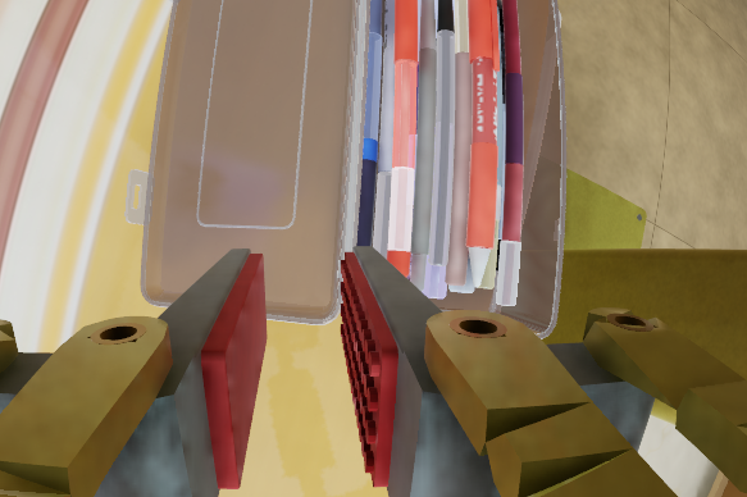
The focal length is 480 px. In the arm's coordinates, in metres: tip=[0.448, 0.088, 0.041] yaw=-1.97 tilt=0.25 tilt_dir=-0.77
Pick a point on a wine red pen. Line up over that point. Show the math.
Wine red pen: at (514, 186)
Spot straight below the gripper: (288, 286)
Error right in the picture ~ 0.095 m
Error up in the picture ~ 0.040 m
Picture right, in the arm's axes = (cos(yaw), sin(yaw)) = (cos(-1.97), sin(-1.97)) = (-0.389, -0.921)
Picture up, in the arm's axes = (-sin(yaw), cos(yaw)) = (0.921, -0.389)
Move = error right * picture right + error up * picture up = 0.095 * (-0.389, -0.921) + 0.040 * (0.921, -0.389) = (0.000, -0.103) m
New position = tip + move = (0.448, 0.088) + (0.000, -0.103) = (0.448, -0.015) m
Length of the move = sqrt(0.000**2 + (-0.103)**2) = 0.103 m
Lined up before the move (within 0.02 m)? 0.103 >= 0.02, so no
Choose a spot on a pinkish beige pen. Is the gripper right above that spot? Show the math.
Pinkish beige pen: at (459, 260)
Spot straight below the gripper: (288, 286)
Error right in the picture ~ 0.069 m
Error up in the picture ~ 0.009 m
Picture right, in the arm's axes = (cos(yaw), sin(yaw)) = (cos(-1.97), sin(-1.97)) = (-0.389, -0.921)
Picture up, in the arm's axes = (-sin(yaw), cos(yaw)) = (0.921, -0.389)
Move = error right * picture right + error up * picture up = 0.069 * (-0.389, -0.921) + 0.009 * (0.921, -0.389) = (-0.019, -0.067) m
New position = tip + move = (0.448, 0.088) + (-0.019, -0.067) = (0.429, 0.021) m
Length of the move = sqrt((-0.019)**2 + (-0.067)**2) = 0.070 m
Lined up (within 0.02 m)? 0.070 >= 0.02, so no
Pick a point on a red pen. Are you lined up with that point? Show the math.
Red pen: at (404, 197)
Spot straight below the gripper: (288, 286)
Error right in the picture ~ 0.046 m
Error up in the picture ~ 0.032 m
Picture right, in the arm's axes = (cos(yaw), sin(yaw)) = (cos(-1.97), sin(-1.97)) = (-0.389, -0.921)
Picture up, in the arm's axes = (-sin(yaw), cos(yaw)) = (0.921, -0.389)
Move = error right * picture right + error up * picture up = 0.046 * (-0.389, -0.921) + 0.032 * (0.921, -0.389) = (0.012, -0.055) m
New position = tip + move = (0.448, 0.088) + (0.012, -0.055) = (0.460, 0.033) m
Length of the move = sqrt(0.012**2 + (-0.055)**2) = 0.056 m
Lined up (within 0.02 m)? 0.056 >= 0.02, so no
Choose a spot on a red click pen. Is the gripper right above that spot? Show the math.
Red click pen: at (481, 14)
Spot straight below the gripper: (288, 286)
Error right in the picture ~ 0.083 m
Error up in the picture ~ 0.115 m
Picture right, in the arm's axes = (cos(yaw), sin(yaw)) = (cos(-1.97), sin(-1.97)) = (-0.389, -0.921)
Picture up, in the arm's axes = (-sin(yaw), cos(yaw)) = (0.921, -0.389)
Move = error right * picture right + error up * picture up = 0.083 * (-0.389, -0.921) + 0.115 * (0.921, -0.389) = (0.074, -0.121) m
New position = tip + move = (0.448, 0.088) + (0.074, -0.121) = (0.522, -0.033) m
Length of the move = sqrt(0.074**2 + (-0.121)**2) = 0.142 m
Lined up (within 0.02 m)? 0.142 >= 0.02, so no
